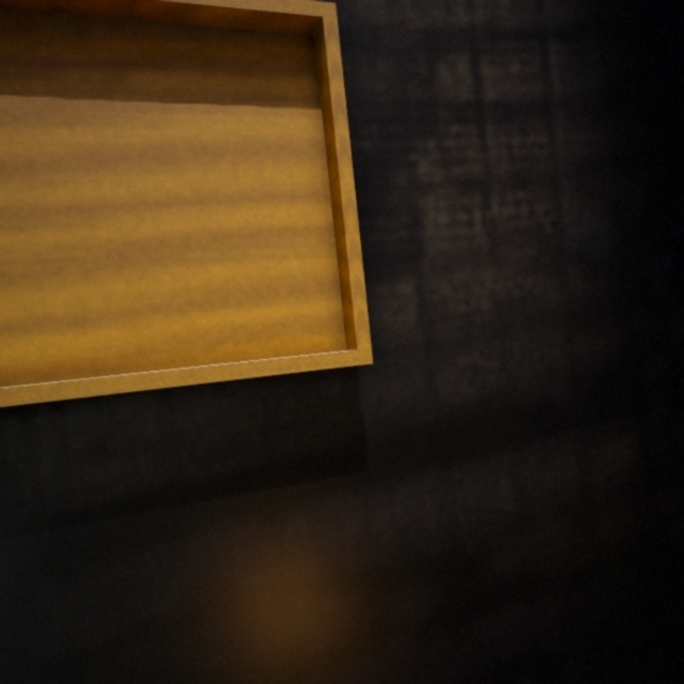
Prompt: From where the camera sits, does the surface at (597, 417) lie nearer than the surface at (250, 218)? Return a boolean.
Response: false

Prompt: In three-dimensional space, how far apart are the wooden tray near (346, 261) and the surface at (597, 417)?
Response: I'd say 20.5 centimeters.

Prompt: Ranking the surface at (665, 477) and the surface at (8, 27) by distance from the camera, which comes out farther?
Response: The surface at (665, 477), it's more distant.

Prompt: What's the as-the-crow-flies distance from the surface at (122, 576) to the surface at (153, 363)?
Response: I'd say 10.4 centimeters.

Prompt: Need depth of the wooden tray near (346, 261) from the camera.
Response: That's 28.5 centimeters.

